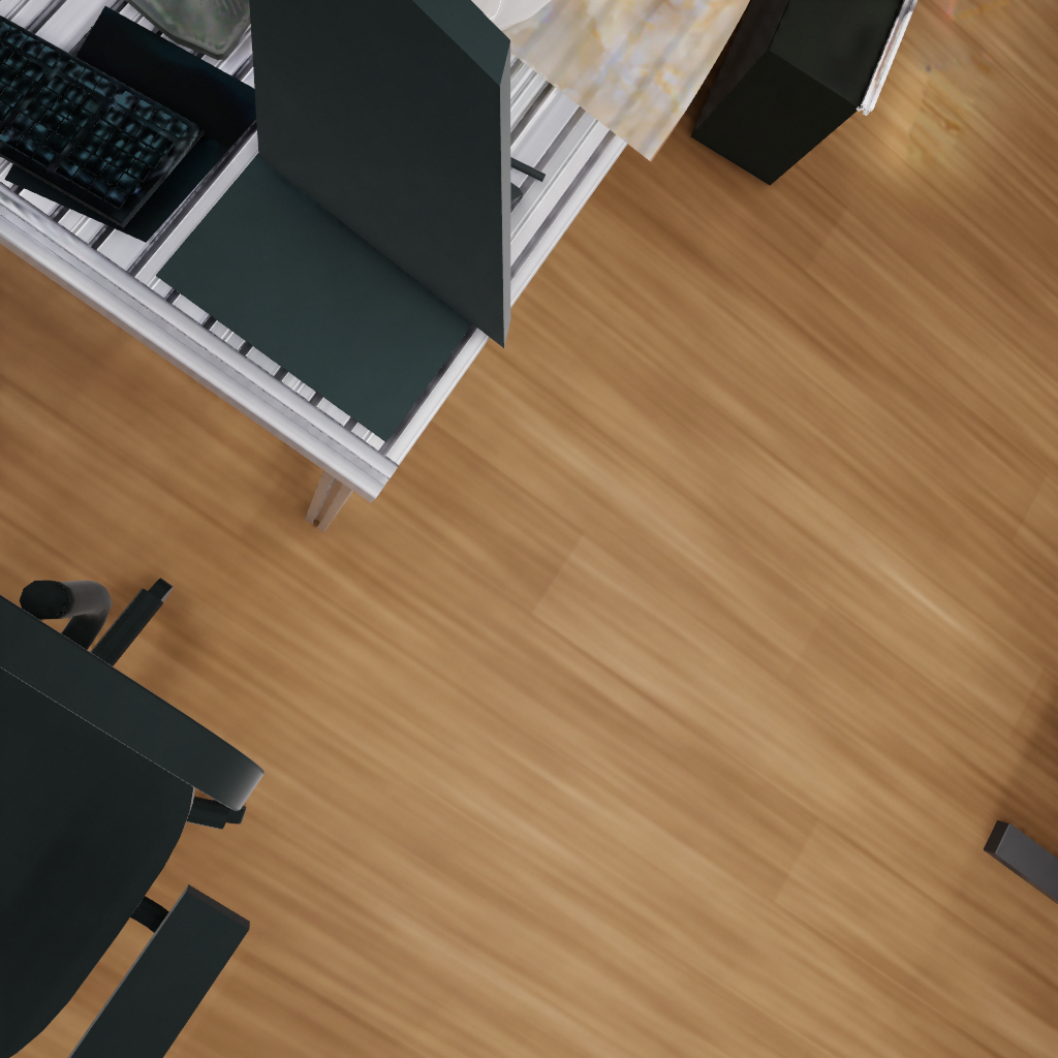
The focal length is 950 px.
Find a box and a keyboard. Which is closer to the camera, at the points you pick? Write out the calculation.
Box: pixel (802, 83), depth ≈ 164.0 cm
Keyboard: pixel (45, 121), depth ≈ 84.6 cm
Depths: 84.6 < 164.0
Answer: keyboard
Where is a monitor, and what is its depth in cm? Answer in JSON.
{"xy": [379, 181], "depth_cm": 80.3}
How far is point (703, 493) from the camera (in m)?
1.835
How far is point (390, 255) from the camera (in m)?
0.926
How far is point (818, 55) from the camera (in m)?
1.625
